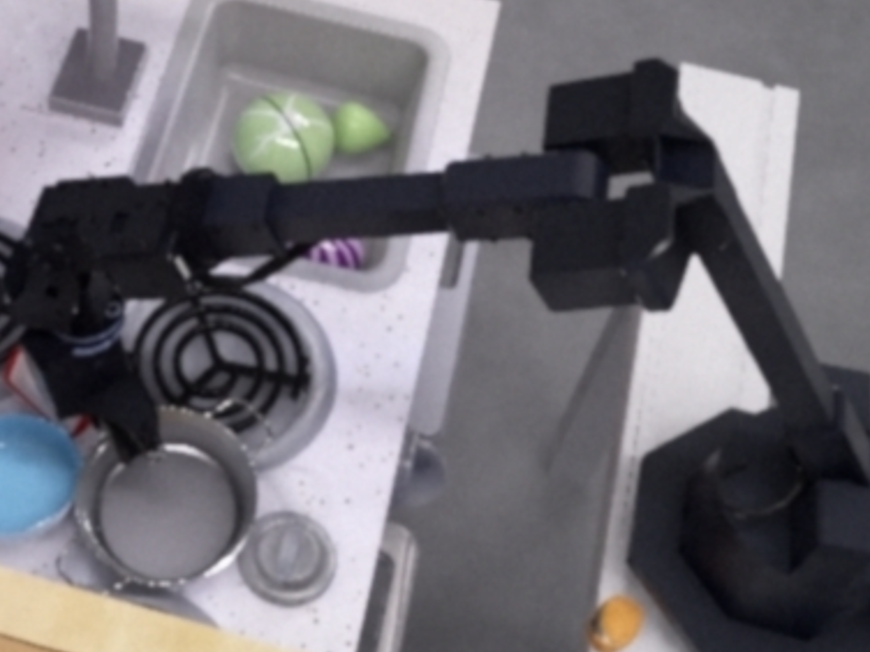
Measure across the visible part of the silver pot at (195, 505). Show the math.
Real span ≈ 10.0 cm
Edge pixels: (76, 474), (254, 517)
Span in the image = √((254 − 76)² + (517 − 474)²) = 183 px
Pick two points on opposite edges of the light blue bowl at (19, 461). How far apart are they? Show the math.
Real span ≈ 7.4 cm
Edge pixels: (6, 413), (6, 542)
Span in the image = 542 − 413 = 129 px
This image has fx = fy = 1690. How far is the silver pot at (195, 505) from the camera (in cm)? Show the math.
Distance from the camera = focal length × real span ÷ span in the image = 1690 × 10.0 ÷ 183 = 92.3 cm
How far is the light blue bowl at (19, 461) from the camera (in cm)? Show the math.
Distance from the camera = focal length × real span ÷ span in the image = 1690 × 7.4 ÷ 129 = 96.9 cm
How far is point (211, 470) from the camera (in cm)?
96.1
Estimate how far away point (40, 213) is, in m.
0.815
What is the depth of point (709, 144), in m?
0.688
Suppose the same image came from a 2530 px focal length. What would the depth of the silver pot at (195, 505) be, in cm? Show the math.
Distance from the camera = focal length × real span ÷ span in the image = 2530 × 10.0 ÷ 183 = 138.3 cm
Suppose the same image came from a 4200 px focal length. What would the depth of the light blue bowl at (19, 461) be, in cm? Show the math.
Distance from the camera = focal length × real span ÷ span in the image = 4200 × 7.4 ÷ 129 = 240.9 cm
